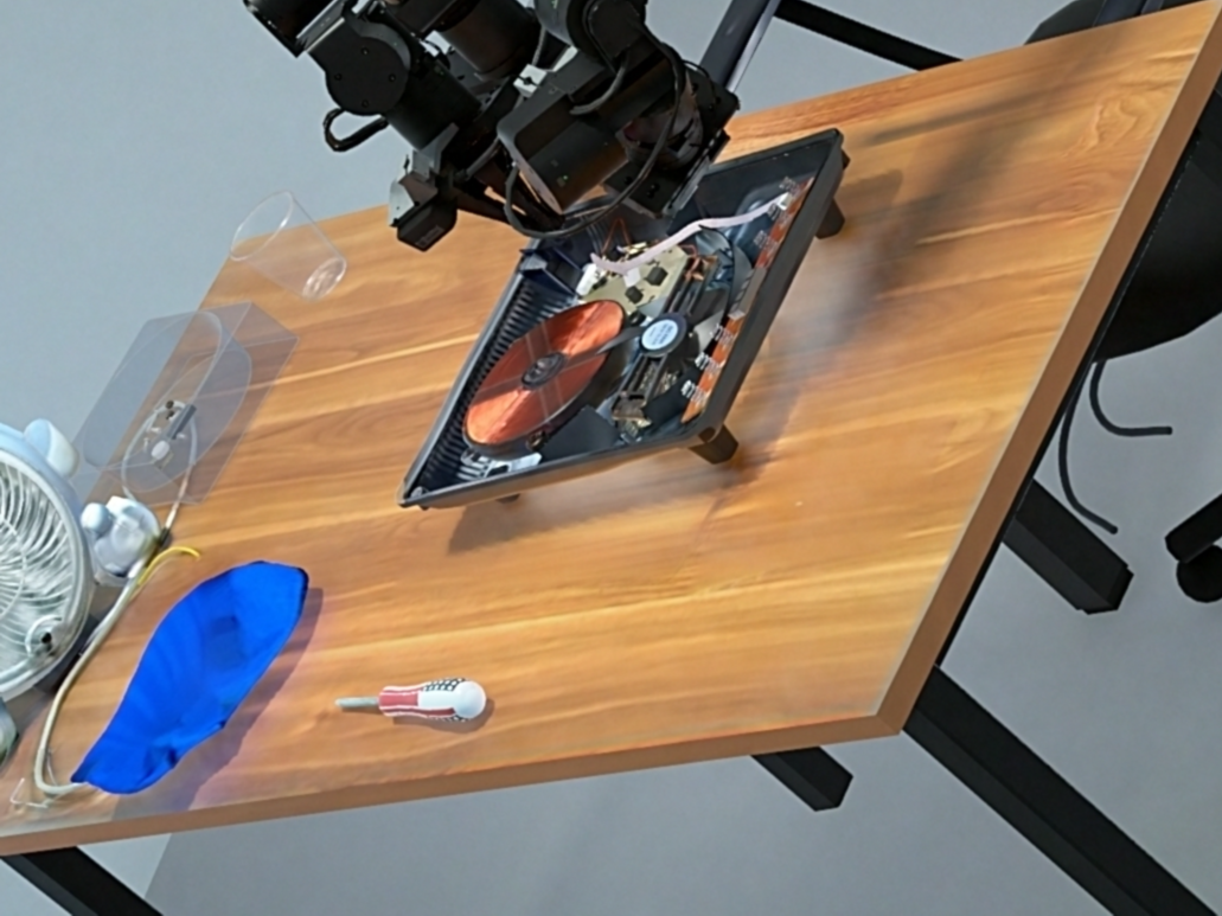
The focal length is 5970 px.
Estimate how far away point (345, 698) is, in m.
4.215
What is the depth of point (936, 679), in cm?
379.6
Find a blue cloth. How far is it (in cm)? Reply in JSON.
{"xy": [200, 692], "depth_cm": 432.6}
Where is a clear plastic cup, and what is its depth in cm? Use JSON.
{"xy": [299, 250], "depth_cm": 469.1}
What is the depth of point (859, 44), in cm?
481.0
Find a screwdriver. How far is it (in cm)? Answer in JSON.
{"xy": [454, 705], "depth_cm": 406.0}
